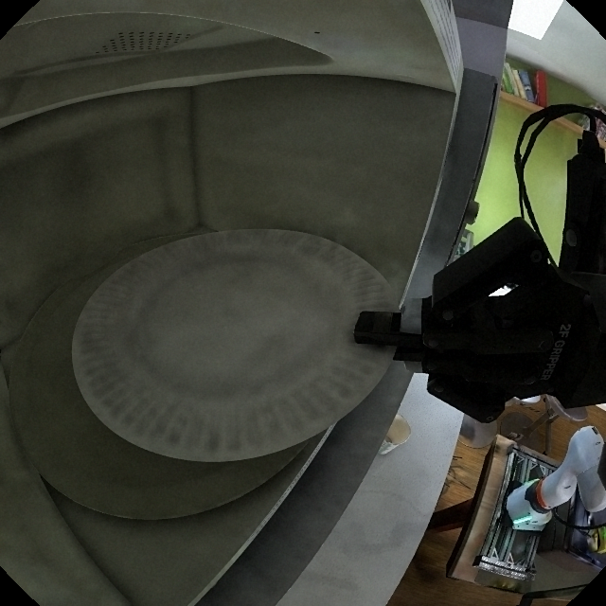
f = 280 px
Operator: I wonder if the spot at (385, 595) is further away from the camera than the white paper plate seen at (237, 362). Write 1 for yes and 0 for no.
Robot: 1
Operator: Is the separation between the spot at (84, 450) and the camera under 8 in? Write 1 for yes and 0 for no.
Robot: 1
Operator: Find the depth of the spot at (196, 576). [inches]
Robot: 3.2 in.
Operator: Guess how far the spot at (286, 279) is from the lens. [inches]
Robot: 8.6 in.
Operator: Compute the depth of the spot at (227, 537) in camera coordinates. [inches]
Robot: 4.0 in.
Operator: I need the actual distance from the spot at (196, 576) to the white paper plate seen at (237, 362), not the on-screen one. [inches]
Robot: 4.9 in.
